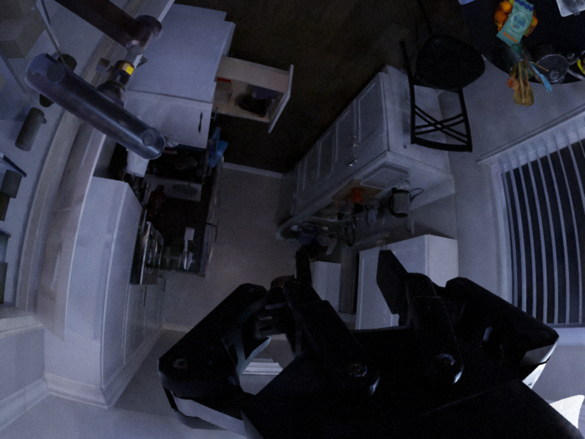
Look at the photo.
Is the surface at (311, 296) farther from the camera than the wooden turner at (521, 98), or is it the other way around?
wooden turner at (521, 98)
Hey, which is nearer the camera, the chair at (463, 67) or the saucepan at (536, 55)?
saucepan
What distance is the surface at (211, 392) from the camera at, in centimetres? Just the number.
6.8
